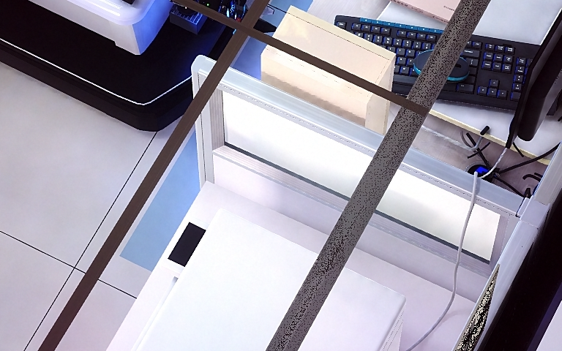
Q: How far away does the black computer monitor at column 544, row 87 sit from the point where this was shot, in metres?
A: 3.97
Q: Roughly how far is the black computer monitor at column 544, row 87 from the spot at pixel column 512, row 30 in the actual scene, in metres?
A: 0.40
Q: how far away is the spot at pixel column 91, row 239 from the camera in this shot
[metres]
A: 5.05
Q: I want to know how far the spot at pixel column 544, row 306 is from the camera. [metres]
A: 4.85
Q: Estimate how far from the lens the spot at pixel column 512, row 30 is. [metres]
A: 4.36
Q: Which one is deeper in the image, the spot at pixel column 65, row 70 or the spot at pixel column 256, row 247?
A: spot at pixel column 65, row 70
